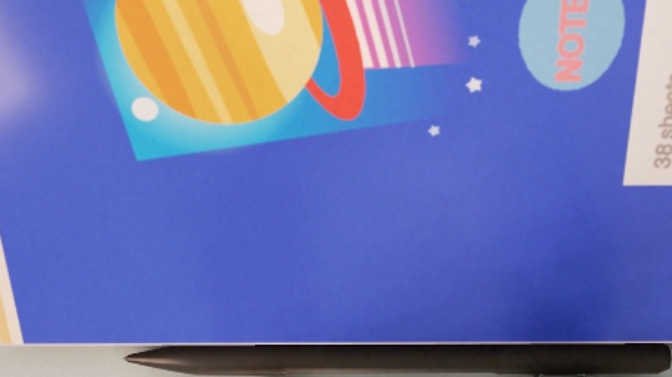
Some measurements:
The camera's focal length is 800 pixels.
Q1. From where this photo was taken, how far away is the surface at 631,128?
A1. That's 0.178 metres.

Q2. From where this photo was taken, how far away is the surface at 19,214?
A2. That's 0.194 metres.

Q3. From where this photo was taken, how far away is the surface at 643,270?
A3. That's 0.191 metres.

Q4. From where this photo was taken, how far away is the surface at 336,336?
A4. That's 0.202 metres.

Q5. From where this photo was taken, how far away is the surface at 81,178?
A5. That's 0.190 metres.

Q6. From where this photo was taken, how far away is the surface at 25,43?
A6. That's 0.178 metres.

